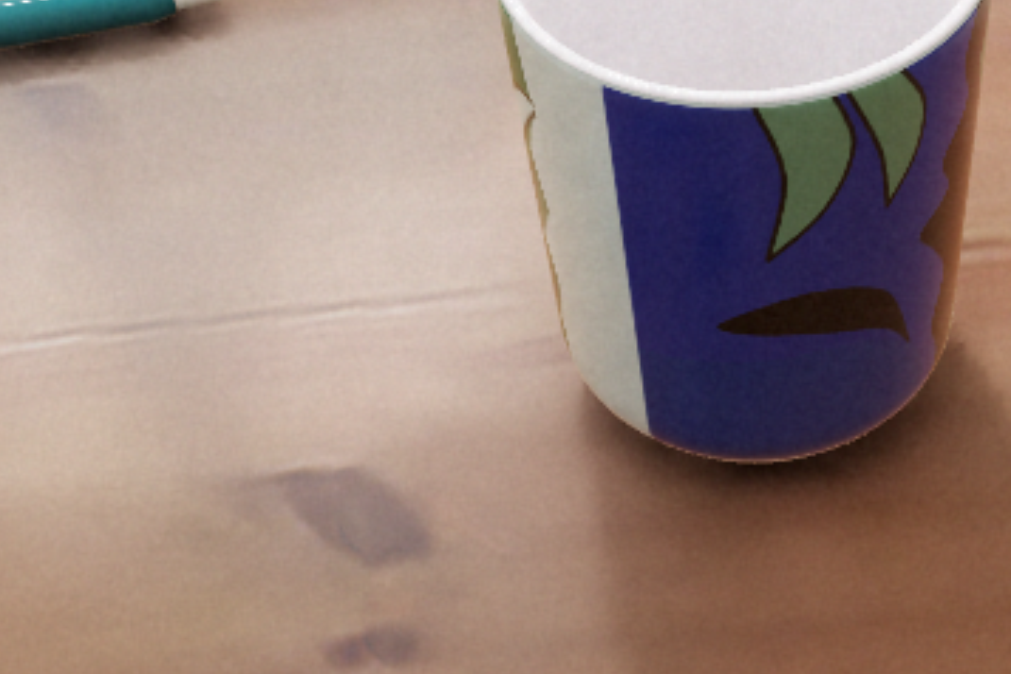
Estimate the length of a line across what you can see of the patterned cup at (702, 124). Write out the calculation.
Physical size ≈ 7.4 cm
Endpoints: (521, 124), (976, 124)
Size in pixels = 976 − 521 = 455 px
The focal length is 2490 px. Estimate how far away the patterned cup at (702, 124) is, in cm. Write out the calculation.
Distance = focal length × physical size / size in pixels = 2490 × 7.4 / 455 = 40.5 cm
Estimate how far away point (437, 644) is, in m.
0.43
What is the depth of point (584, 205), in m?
0.41
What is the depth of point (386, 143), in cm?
51.9
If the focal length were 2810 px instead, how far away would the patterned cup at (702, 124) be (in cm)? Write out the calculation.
Distance = focal length × physical size / size in pixels = 2810 × 7.4 / 455 = 45.7 cm
